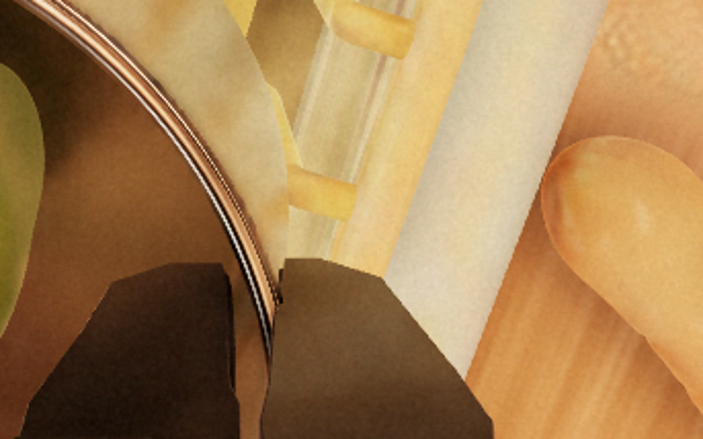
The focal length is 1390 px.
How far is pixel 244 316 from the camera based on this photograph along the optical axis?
189 millimetres

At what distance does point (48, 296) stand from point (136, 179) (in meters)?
0.021

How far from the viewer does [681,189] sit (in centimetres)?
27.9

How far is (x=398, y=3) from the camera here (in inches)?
8.22

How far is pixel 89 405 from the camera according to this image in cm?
10.4

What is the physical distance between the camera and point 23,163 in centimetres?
14.9

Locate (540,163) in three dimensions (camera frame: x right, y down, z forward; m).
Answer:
(0.028, -0.008, 0.212)

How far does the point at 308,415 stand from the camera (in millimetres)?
99

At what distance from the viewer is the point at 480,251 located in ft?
0.708

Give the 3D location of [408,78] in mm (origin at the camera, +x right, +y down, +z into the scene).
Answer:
(8, -20, 197)

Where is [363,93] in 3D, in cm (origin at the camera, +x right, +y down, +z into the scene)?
(0.2, -1.9, 21.6)

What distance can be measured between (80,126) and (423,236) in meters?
0.059

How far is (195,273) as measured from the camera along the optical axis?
13.0 centimetres

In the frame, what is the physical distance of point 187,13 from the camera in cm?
15.1

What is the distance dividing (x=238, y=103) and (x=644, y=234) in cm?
14.4
